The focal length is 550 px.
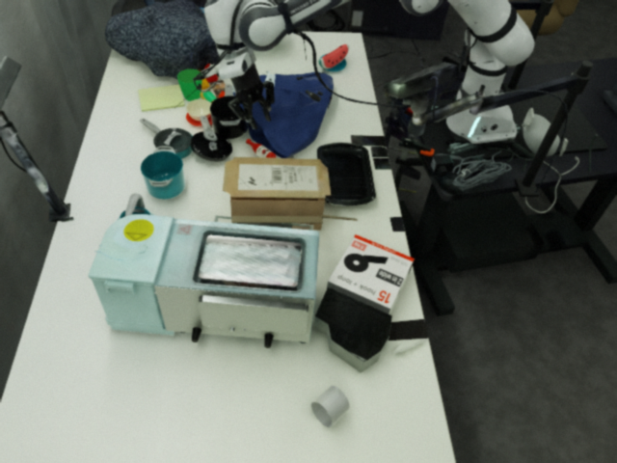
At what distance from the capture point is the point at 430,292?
2241mm

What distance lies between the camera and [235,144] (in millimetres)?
1662

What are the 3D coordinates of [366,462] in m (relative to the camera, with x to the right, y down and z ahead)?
(0.115, 0.454, 1.081)

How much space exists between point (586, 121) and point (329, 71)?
90.2 cm

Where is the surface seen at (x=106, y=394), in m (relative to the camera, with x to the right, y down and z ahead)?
(-0.418, 0.338, 1.138)

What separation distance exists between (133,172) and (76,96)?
104.1 cm

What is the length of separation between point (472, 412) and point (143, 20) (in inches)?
69.85

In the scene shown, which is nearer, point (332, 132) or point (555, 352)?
point (332, 132)

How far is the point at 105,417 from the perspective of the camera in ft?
3.638

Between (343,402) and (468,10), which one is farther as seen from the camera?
(468,10)

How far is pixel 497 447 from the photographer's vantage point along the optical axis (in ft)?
6.201

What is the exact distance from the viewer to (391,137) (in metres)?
2.921

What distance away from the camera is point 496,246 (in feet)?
7.432

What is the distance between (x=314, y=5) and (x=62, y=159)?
1.320 meters

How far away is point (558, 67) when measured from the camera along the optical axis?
6.962 feet

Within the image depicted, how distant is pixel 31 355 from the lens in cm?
118.5

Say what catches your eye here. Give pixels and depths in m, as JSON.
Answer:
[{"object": "teal pot", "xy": [167, 180], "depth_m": 1.434}, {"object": "light blue toy oven", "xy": [138, 284], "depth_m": 1.083}, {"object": "brown cardboard box", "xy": [269, 183], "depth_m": 1.392}]
